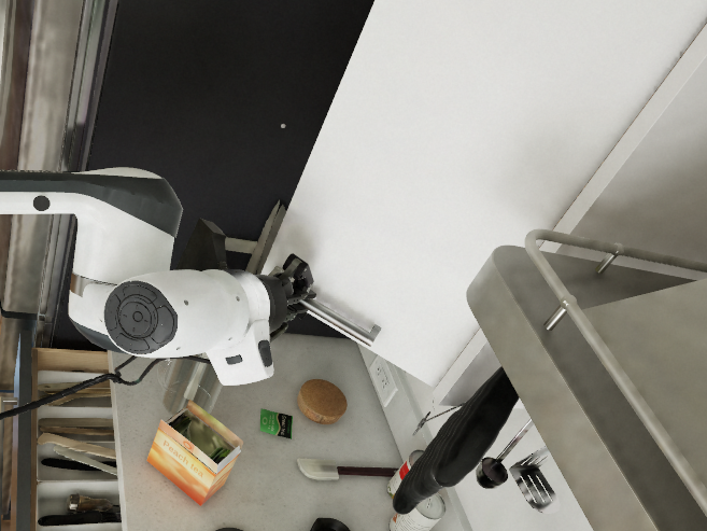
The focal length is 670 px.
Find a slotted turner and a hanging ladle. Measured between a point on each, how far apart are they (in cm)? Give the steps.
Slotted turner: pixel (538, 506), depth ≈ 103.3 cm
Hanging ladle: pixel (496, 472), depth ≈ 104.5 cm
Difference in the image plane ≈ 8.0 cm
Depth difference = 104.5 − 103.3 = 1.2 cm
Distance = √(difference in the image plane² + depth difference²) = √(8.0² + 1.2²) = 8.1 cm
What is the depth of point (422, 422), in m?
0.99
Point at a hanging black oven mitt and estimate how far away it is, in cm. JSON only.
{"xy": [455, 441], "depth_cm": 79.0}
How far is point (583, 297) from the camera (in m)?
0.66
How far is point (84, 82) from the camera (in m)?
1.12
